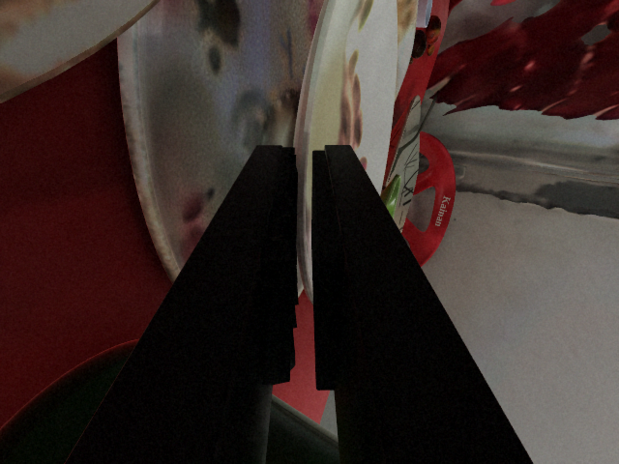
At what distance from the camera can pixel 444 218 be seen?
0.857 meters

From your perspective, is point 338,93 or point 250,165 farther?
point 338,93

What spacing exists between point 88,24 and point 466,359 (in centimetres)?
4.4

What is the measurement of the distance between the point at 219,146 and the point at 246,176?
64 mm

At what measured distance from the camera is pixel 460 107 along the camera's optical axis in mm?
757

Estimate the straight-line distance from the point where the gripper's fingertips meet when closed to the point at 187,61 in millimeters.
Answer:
56

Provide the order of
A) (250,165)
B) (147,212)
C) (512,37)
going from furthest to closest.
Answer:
1. (512,37)
2. (147,212)
3. (250,165)

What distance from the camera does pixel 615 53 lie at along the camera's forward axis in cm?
51.3

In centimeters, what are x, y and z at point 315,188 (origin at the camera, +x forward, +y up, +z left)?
(5.5, 0.8, -0.1)

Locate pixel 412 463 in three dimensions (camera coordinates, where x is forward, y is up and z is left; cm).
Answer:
(1.8, -1.3, -0.6)

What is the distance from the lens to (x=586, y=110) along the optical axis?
660 millimetres

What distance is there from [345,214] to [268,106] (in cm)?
10.7

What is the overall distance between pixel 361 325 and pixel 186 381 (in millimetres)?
14

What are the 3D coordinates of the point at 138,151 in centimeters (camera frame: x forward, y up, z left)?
(7.7, 2.0, 4.2)

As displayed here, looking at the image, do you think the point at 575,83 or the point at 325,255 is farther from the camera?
the point at 575,83

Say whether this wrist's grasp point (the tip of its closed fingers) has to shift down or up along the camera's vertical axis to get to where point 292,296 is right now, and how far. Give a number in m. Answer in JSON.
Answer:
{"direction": "down", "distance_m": 0.019}

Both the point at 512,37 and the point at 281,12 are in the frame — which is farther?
the point at 512,37

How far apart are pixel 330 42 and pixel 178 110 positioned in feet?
0.166

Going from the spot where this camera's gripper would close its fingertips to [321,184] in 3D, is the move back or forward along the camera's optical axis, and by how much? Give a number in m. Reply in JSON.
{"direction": "back", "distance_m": 0.026}

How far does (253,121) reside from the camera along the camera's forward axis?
0.423ft

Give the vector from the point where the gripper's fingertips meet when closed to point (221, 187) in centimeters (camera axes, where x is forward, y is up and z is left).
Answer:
(3.8, 0.9, 3.2)

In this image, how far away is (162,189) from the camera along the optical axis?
0.095 meters

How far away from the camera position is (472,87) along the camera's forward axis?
680 millimetres

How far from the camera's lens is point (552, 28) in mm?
509

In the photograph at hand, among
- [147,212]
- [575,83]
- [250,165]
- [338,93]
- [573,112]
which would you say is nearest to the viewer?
[250,165]

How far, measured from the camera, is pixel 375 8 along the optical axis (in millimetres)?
118

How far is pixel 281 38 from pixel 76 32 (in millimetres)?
122
